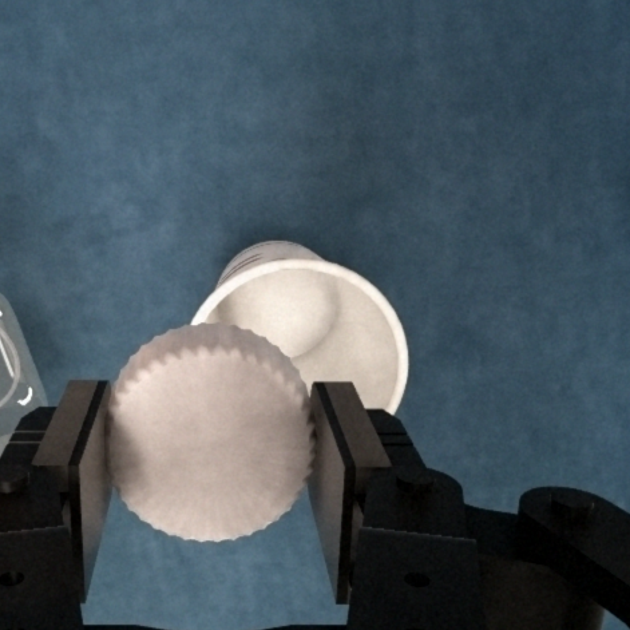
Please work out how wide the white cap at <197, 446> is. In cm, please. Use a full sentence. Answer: The width of the white cap at <197, 446> is 3.5 centimeters.
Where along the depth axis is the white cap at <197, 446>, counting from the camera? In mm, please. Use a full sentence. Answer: From where the picture was taken, the white cap at <197, 446> is about 147 millimeters away.
